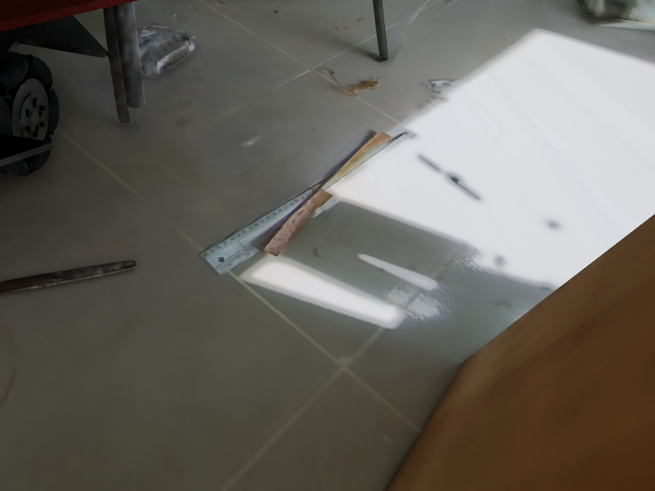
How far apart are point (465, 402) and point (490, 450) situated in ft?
0.452

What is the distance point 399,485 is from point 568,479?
27.4 cm

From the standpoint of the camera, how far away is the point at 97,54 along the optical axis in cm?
70.1

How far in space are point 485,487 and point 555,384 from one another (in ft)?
0.251

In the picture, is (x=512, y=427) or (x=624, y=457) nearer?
(x=624, y=457)

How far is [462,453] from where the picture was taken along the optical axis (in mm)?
423

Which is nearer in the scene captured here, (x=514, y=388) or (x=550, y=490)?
(x=550, y=490)

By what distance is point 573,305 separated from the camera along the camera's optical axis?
43.7cm

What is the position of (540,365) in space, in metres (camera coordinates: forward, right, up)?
(0.408, 0.150, -0.085)

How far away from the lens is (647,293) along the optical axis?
333 millimetres

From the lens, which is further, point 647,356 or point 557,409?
point 557,409

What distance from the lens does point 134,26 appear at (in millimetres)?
571

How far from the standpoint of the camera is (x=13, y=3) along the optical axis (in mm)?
498

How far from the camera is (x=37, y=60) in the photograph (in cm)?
66.5

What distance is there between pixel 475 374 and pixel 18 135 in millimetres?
560

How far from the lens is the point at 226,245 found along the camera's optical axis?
0.701 meters

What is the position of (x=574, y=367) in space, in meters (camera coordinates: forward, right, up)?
(0.351, 0.150, -0.074)
